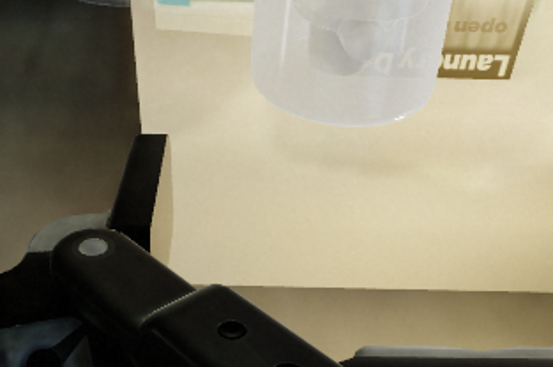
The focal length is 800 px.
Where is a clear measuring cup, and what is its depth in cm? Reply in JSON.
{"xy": [347, 43], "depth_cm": 23.3}
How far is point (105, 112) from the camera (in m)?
2.123
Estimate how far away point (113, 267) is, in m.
0.107
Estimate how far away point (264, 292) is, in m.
1.694
